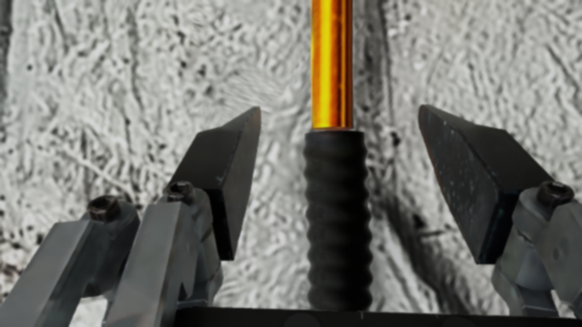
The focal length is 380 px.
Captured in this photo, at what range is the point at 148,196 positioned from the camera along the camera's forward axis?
0.188 m

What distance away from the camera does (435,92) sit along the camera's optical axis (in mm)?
180

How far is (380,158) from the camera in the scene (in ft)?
0.594

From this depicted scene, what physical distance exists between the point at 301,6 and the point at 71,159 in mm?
138

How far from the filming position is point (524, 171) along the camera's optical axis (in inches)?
3.07

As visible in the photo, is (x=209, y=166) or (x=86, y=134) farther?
(x=86, y=134)

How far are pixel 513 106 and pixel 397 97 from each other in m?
0.054

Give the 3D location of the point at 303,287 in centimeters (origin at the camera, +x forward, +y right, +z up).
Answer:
(18.3, 0.6, -6.0)

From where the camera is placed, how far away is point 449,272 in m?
0.179

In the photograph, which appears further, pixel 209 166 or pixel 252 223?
pixel 252 223

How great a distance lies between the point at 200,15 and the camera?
18.7 centimetres

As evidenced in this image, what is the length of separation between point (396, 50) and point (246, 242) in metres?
0.118

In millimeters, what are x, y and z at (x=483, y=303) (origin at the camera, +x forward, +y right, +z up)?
(178, 91, -66)

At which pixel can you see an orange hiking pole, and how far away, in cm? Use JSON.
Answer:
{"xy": [325, 194], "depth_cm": 15.6}

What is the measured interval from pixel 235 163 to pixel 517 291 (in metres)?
0.064

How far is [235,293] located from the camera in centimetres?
18.5

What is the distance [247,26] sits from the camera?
18.5 cm

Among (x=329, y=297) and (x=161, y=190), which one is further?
(x=161, y=190)
